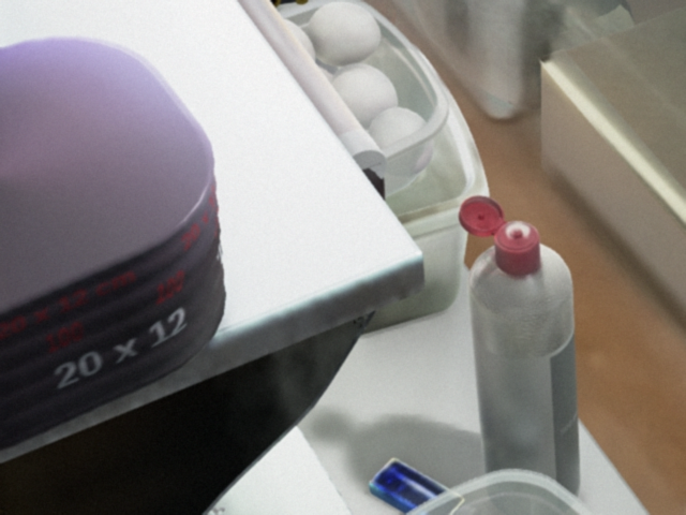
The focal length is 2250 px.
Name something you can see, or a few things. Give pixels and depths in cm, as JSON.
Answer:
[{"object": "translucent bottle", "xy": [519, 407], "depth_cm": 137.4}]

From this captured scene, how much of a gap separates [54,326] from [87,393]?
3.8 cm

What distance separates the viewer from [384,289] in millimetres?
795

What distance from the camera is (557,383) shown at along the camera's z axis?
1367mm

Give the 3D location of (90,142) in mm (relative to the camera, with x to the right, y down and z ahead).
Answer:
(-84, -38, 748)

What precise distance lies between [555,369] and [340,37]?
30.6 cm

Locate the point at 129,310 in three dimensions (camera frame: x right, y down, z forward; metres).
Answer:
(-0.069, 0.017, 0.728)

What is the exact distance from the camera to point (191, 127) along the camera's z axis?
2.460ft

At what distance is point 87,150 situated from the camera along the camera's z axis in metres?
0.74

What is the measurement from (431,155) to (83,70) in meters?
0.74

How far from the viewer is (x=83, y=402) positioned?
747 mm

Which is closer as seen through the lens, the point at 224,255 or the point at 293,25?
the point at 224,255

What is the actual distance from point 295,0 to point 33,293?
69.3 centimetres

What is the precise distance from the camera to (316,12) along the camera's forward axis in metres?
1.55

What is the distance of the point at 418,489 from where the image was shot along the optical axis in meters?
1.47

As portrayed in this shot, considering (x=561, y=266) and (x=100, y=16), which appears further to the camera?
(x=561, y=266)

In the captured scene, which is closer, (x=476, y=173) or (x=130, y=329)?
(x=130, y=329)

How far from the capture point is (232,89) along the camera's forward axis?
2.820 feet
